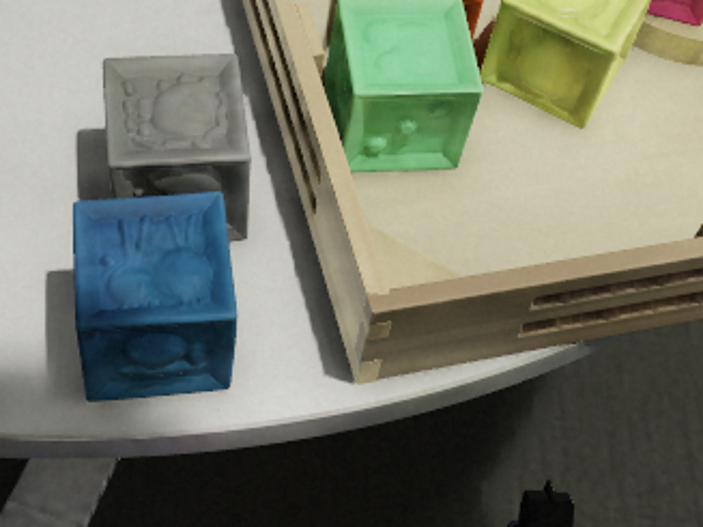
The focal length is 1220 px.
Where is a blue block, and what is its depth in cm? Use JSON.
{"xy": [188, 330], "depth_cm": 41.8}
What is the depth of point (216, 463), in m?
1.20
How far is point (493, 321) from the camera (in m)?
0.45
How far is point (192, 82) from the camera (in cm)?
47.2
